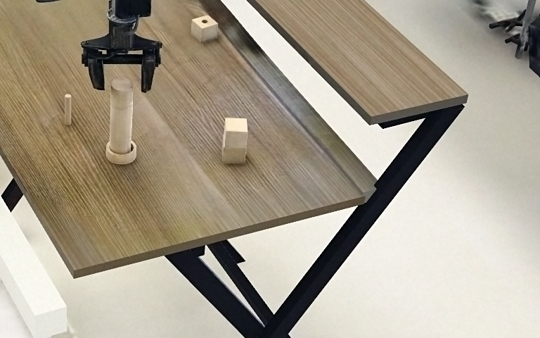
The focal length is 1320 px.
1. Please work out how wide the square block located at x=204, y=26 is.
0.05 meters
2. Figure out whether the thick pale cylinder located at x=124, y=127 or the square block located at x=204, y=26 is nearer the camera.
the thick pale cylinder
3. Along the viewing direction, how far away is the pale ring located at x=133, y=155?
1.77 meters
